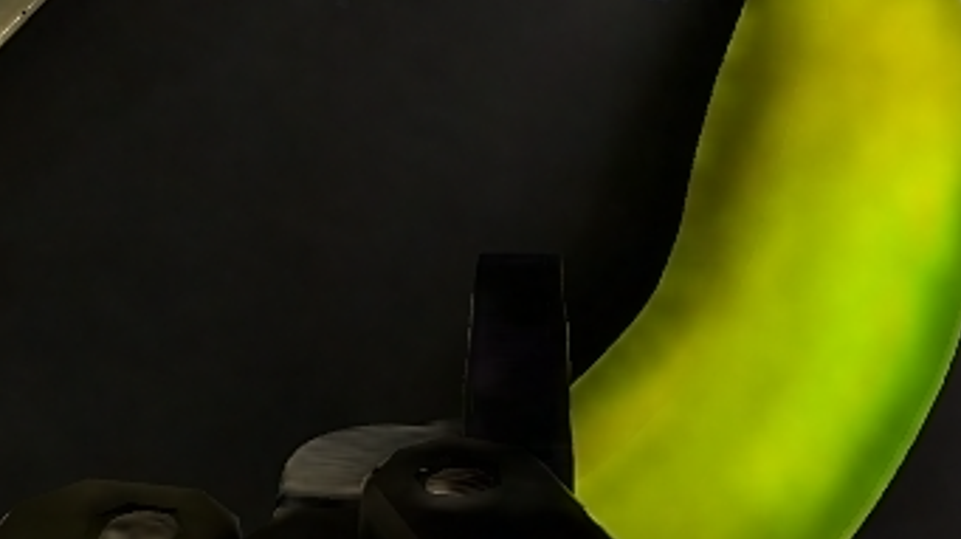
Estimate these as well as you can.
<question>Which gripper-frame move puts the fingers right at the yellow banana seen at (886,238)?</question>
<answer>0.1 cm to the right, then 0.7 cm up, then 0.6 cm forward</answer>
<question>Check whether the spot at (722,125) lies right of the TCP.</question>
<answer>no</answer>
<question>In the image from the wrist camera, what shift lines the gripper up on the spot at (900,80)?</question>
<answer>0.3 cm to the right, then 1.9 cm up</answer>
